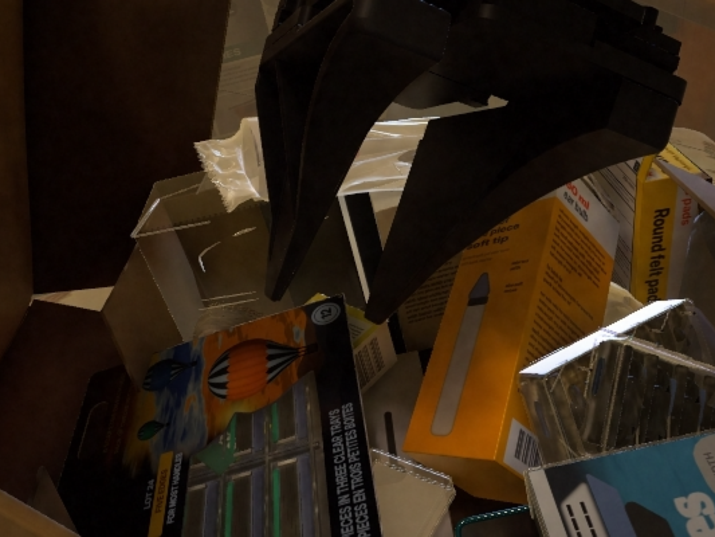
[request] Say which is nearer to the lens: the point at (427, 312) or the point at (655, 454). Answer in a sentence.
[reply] I'd say the point at (655, 454).
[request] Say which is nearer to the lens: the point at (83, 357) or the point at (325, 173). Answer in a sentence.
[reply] I'd say the point at (325, 173).
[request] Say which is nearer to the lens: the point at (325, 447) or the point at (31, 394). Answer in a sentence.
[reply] I'd say the point at (325, 447).
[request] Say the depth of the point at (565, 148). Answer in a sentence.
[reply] The camera is 172mm from the point at (565, 148).
